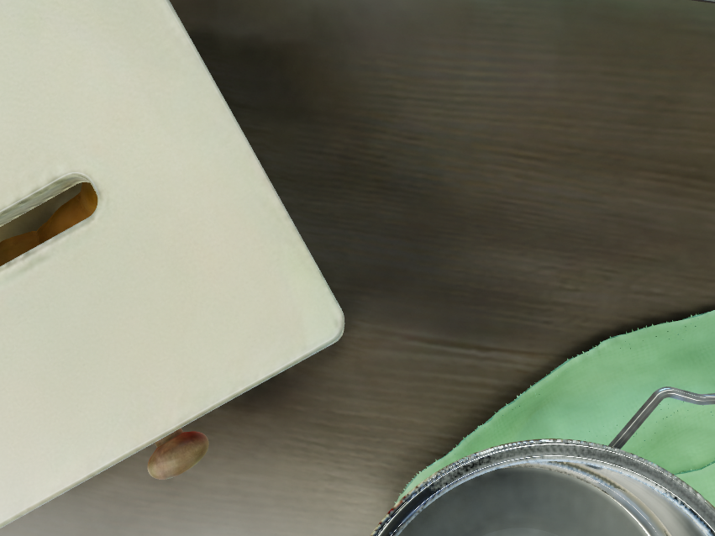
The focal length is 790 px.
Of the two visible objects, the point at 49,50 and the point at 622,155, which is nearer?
the point at 49,50

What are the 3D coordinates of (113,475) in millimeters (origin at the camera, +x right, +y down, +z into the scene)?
(-103, 88, 326)

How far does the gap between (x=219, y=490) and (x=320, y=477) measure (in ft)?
0.140

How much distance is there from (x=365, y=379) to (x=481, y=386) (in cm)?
4.9

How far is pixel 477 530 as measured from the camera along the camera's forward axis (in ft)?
0.656

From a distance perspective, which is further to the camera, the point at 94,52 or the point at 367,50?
the point at 367,50

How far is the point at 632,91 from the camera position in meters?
0.346

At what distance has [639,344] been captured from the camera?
327 millimetres

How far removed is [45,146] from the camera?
0.228 metres

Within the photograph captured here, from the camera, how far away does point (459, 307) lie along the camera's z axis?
335 mm

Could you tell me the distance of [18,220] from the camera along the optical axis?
1.056ft

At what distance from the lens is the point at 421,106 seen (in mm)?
344

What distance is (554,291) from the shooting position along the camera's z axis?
33.7cm

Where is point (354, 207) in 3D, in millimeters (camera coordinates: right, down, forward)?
(-2, -26, 339)

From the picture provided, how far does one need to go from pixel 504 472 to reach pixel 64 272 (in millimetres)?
135

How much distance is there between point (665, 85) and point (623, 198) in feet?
0.171
